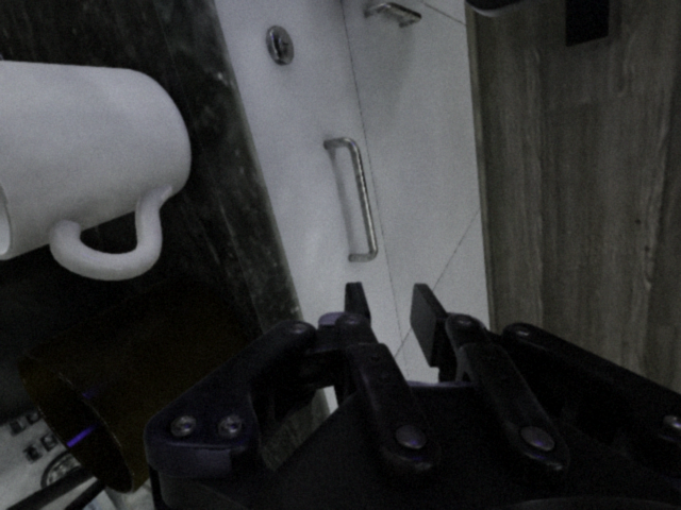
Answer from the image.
1. Based on the wrist camera, what up or down move of the end effector aligns it with pixel column 401, row 361? [centimetres]
down 18.4 centimetres
2. can u tell if pixel column 14, row 291 is left or right of gripper
left
3. How far is pixel column 401, row 361 laterally from where the fingertips are? [centimetres]
right 6.2 centimetres
4. how far ahead of the gripper tips is pixel column 401, row 361 along its axis
[centimetres]
21.9 centimetres
